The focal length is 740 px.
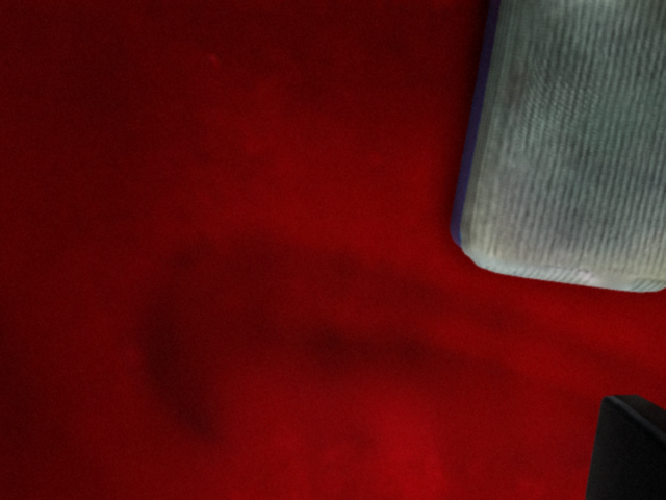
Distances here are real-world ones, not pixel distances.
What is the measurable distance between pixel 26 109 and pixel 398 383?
12.3 centimetres

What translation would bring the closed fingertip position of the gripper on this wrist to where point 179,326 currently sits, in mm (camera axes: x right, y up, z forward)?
(-36, 11, 83)

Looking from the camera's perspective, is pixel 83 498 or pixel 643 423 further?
pixel 83 498

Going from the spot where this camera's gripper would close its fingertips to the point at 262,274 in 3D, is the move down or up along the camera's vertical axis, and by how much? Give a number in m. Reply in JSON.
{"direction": "up", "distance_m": 0.025}

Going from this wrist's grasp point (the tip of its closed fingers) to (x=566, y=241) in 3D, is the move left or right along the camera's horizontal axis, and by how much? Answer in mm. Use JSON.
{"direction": "right", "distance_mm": 61}

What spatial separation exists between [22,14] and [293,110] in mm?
72

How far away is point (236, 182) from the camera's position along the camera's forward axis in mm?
196

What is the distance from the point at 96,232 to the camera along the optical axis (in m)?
0.196

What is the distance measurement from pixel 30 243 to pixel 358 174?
0.291 feet

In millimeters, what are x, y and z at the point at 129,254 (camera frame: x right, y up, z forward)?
(-54, -1, 197)

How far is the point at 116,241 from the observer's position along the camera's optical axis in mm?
196

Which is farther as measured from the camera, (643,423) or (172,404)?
(172,404)

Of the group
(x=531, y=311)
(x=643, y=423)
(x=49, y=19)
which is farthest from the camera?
(x=531, y=311)

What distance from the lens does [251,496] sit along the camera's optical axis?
0.210 m

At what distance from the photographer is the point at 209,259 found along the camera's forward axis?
0.199 metres

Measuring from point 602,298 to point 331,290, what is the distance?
7.6 centimetres

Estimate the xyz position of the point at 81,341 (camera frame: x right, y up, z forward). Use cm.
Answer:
(-6.8, -2.5, 20.0)

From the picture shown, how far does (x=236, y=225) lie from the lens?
0.198m

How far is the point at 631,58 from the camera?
16.8cm

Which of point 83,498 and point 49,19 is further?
point 83,498

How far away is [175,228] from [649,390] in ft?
0.466

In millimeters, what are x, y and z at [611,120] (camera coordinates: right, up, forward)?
(64, 30, 170)

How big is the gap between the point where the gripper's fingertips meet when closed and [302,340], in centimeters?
8.6

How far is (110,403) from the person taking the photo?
20.3 centimetres

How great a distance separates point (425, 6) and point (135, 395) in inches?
5.12

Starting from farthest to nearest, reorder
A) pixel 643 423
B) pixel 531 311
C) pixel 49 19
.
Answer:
pixel 531 311 → pixel 49 19 → pixel 643 423

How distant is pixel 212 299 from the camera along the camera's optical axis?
200 millimetres
